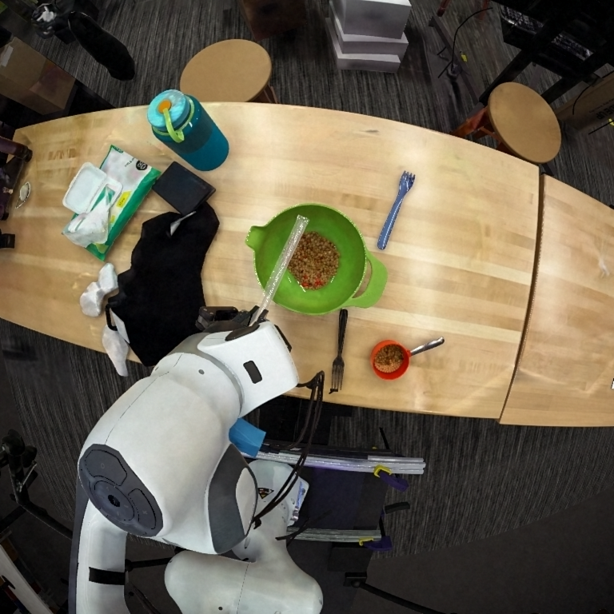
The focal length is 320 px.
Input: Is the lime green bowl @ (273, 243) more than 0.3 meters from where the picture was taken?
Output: yes
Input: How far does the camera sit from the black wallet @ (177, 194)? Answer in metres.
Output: 0.579
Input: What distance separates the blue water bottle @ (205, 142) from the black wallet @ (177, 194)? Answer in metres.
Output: 0.144
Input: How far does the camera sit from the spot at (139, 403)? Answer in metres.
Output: 0.181
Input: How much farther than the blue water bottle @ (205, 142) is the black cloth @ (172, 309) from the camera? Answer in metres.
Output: 0.126
